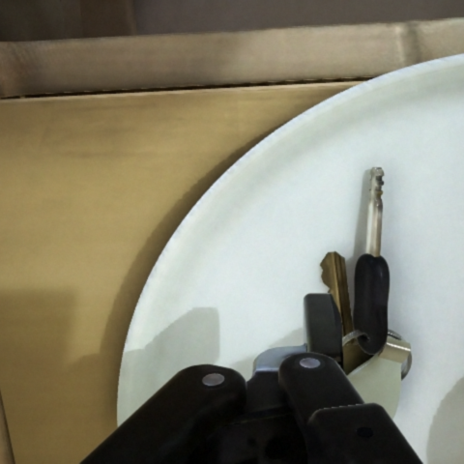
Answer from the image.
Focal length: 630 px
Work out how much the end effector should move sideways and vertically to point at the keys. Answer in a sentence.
The lateral and vertical move bringing the gripper in line with the keys is 0.4 cm left and 3.1 cm down.
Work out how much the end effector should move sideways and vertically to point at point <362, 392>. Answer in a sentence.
The lateral and vertical move bringing the gripper in line with point <362, 392> is 0.5 cm left and 4.3 cm down.
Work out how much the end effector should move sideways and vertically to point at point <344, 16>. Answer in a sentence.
The lateral and vertical move bringing the gripper in line with point <344, 16> is 0.0 cm left and 8.6 cm up.
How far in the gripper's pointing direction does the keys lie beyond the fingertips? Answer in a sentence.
The remaining forward travel before the fingers are even with the keys is 4.2 cm.
